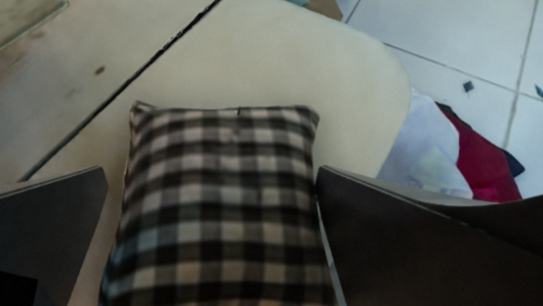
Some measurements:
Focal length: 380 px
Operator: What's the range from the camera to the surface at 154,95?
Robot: 18.4 cm.
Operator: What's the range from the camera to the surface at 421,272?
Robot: 7.3 cm.
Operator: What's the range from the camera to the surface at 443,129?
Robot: 58.1 cm.
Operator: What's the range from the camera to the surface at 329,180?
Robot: 12.1 cm.
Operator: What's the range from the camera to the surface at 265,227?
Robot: 12.1 cm.
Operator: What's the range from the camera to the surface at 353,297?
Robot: 10.8 cm.
